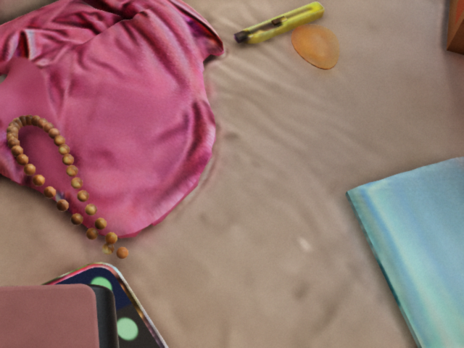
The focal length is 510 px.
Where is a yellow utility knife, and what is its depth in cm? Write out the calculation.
Pixel: (310, 9)
Opposite edges: (276, 16), (283, 33)
Span in pixels = sqrt((283 - 276)^2 + (33 - 16)^2) = 18 px
Actual span: about 1.7 cm
Distance from the camera = focal length * actual span / span in pixels = 510 * 1.7 / 18 = 48.2 cm
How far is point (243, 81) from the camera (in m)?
0.447
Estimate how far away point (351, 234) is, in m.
0.380
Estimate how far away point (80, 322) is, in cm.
9.2
